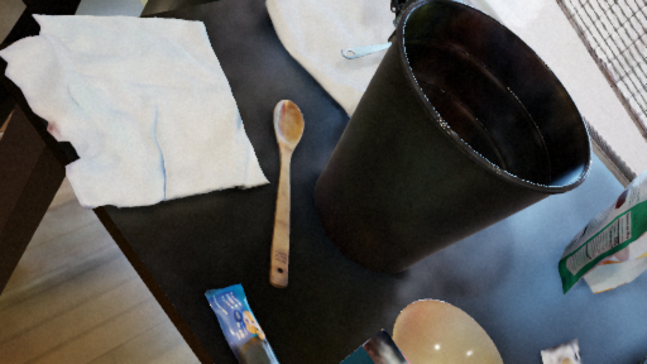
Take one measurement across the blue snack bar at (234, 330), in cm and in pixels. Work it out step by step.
Physical size ≈ 4.1 cm
Opposite edges: (223, 336), (256, 320)
Size in pixels = √((256 - 223)² + (336 - 320)²) = 37 px
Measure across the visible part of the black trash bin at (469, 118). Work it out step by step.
Physical size ≈ 32.2 cm
Opposite edges: (317, 179), (550, 69)
Size in pixels = √((550 - 317)² + (179 - 69)²) = 258 px
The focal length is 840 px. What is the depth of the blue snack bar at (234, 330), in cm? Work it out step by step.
Distance = focal length · physical size / size in pixels = 840 · 4.1 / 37 = 93.1 cm
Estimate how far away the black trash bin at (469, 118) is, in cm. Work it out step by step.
Distance = focal length · physical size / size in pixels = 840 · 32.2 / 258 = 104.8 cm
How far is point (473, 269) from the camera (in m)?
1.17
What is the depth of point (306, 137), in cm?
114.5
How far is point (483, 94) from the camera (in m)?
1.08
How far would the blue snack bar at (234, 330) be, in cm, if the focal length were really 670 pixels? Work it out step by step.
Distance = focal length · physical size / size in pixels = 670 · 4.1 / 37 = 74.2 cm
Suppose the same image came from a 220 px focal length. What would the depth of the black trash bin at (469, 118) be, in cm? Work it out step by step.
Distance = focal length · physical size / size in pixels = 220 · 32.2 / 258 = 27.5 cm
